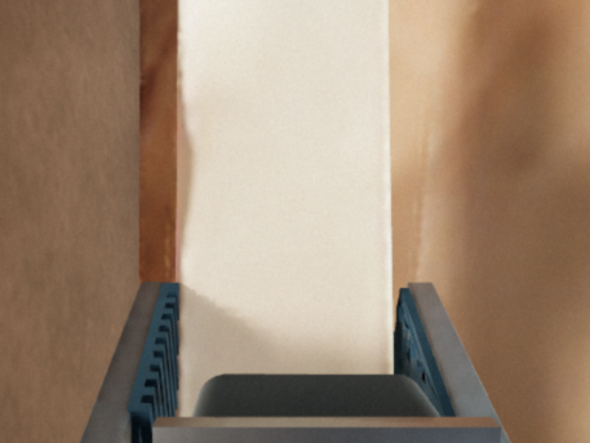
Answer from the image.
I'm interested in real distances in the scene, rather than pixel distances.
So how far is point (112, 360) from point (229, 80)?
approx. 6.8 centimeters

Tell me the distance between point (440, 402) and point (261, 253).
approx. 5.1 centimeters

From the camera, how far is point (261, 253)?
approx. 13.9 centimeters

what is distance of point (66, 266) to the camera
approx. 26.0 centimeters

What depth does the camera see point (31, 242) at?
approx. 23.1 centimeters

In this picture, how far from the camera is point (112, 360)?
approx. 11.6 centimeters

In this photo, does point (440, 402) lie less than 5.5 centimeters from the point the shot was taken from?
no

